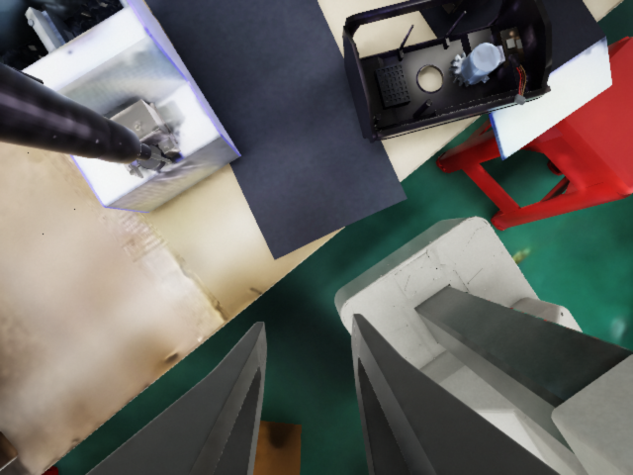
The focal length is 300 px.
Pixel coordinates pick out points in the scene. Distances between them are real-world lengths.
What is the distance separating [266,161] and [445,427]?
1.069 ft

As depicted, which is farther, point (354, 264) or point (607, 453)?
point (354, 264)

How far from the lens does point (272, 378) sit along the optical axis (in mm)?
1083

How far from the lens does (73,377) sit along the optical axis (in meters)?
0.34

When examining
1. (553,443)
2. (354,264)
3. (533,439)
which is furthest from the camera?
(354,264)

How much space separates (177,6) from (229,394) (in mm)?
424

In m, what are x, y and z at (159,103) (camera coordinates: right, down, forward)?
(-0.137, -0.117, 0.265)

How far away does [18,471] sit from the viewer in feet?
1.12

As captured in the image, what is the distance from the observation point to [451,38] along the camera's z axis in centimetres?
33.6

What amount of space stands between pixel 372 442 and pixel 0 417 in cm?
47.0

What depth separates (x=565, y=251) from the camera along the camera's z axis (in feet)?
3.65

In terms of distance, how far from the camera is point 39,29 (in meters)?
0.21

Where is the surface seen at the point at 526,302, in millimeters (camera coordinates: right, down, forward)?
(574, 177, 831)

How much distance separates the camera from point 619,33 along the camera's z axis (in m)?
1.11

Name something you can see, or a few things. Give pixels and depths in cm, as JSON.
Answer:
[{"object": "black fan housing", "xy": [486, 86], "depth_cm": 33.9}]

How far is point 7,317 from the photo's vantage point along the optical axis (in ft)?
1.11

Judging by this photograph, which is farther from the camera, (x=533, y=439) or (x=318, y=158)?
(x=533, y=439)

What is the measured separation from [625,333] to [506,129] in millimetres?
1285
